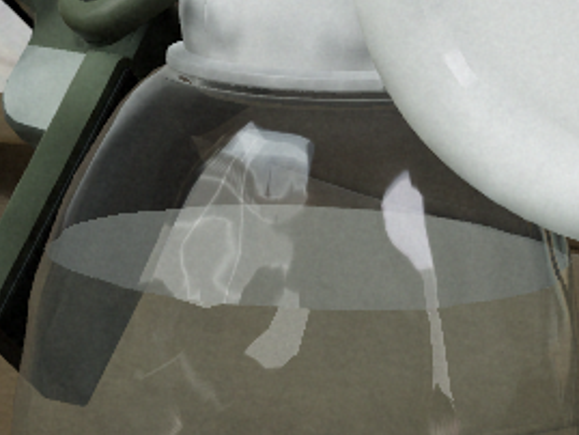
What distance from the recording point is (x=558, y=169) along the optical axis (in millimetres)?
286

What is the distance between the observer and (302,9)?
453mm

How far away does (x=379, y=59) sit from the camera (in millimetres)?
287

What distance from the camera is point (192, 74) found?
46.0 centimetres

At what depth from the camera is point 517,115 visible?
0.287m

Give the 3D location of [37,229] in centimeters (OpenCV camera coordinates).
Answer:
(-2.9, 0.1, 50.0)

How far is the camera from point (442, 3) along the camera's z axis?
0.940ft

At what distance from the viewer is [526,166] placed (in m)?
0.286

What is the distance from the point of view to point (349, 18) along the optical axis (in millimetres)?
453

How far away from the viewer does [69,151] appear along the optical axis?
19.80 inches
